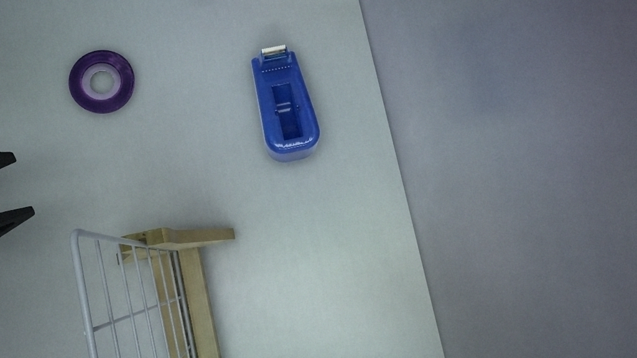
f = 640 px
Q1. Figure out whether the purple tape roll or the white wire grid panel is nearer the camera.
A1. Between the purple tape roll and the white wire grid panel, the nearer to the camera turns out to be the white wire grid panel.

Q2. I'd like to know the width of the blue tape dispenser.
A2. Width-wise, the blue tape dispenser comes in at 5.5 cm.

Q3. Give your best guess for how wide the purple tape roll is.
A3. A gripper closing on the purple tape roll needs an opening of about 7.0 cm.

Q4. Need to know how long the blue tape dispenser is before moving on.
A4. The longest visible dimension of the blue tape dispenser is 12.1 cm.

